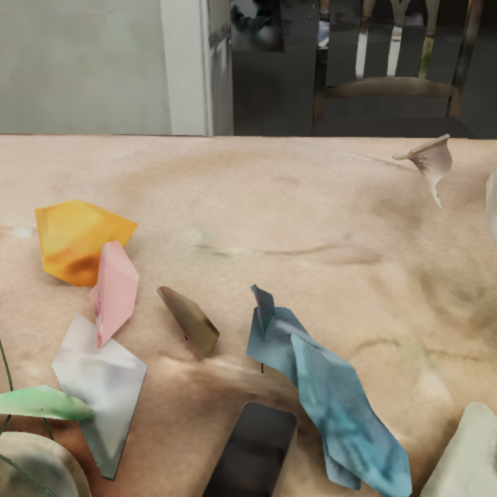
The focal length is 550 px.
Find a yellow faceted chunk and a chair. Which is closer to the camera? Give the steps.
Yellow faceted chunk: at (73, 249), depth ≈ 30.5 cm
Chair: at (347, 92), depth ≈ 140.8 cm
Comparison: 30.5 < 140.8
Closer: yellow faceted chunk
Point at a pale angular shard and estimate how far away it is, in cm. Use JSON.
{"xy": [81, 371], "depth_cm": 27.0}
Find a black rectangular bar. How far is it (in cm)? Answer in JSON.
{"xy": [233, 479], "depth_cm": 20.1}
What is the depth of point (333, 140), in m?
0.496
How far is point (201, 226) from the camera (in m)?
0.381
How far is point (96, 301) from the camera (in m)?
0.285
